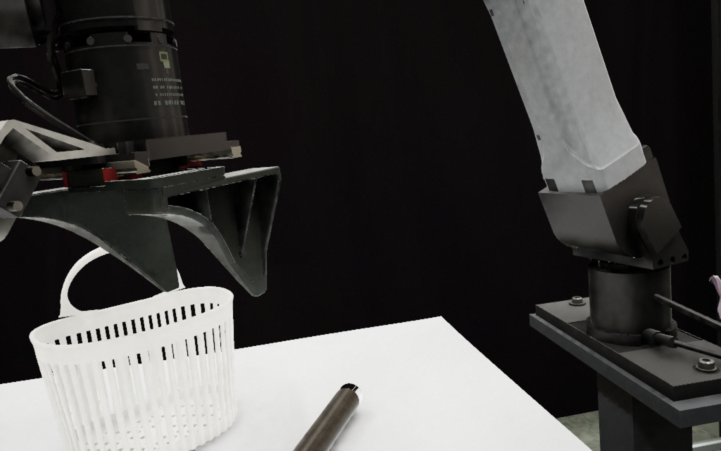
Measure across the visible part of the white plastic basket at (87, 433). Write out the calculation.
Actual span ≈ 12.9 cm
Opposite edges: (34, 349), (234, 349)
Apparent span = 234 - 34 = 200 px
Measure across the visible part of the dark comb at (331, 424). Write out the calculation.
Actual span ≈ 1.8 cm
Opposite edges: (319, 414), (341, 431)
Apparent span = sqrt((341 - 319)^2 + (431 - 414)^2) = 28 px
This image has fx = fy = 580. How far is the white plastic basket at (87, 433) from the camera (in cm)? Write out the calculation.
Depth = focal length * actual span / apparent span = 580 * 12.9 / 200 = 37.4 cm
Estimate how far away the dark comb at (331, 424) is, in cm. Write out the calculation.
Depth = focal length * actual span / apparent span = 580 * 1.8 / 28 = 37.3 cm
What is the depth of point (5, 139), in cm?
25.0
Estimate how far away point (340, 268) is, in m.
1.38
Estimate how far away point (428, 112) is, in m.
1.34
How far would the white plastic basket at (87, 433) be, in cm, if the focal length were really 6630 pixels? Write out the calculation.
Depth = focal length * actual span / apparent span = 6630 * 12.9 / 200 = 427.6 cm
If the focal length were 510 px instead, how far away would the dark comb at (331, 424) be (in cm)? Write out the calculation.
Depth = focal length * actual span / apparent span = 510 * 1.8 / 28 = 32.8 cm
